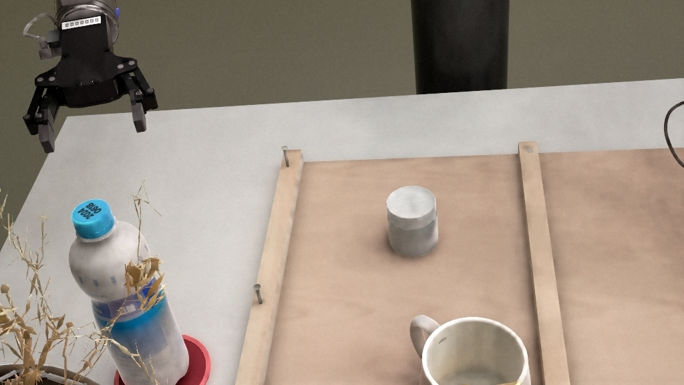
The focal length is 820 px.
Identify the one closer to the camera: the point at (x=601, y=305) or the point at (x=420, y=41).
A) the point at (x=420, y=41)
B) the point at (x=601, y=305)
B
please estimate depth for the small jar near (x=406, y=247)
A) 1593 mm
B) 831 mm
B
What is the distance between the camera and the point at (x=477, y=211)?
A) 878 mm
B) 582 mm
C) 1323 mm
A
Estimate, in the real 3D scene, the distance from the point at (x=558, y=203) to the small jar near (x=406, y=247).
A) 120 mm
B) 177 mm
B
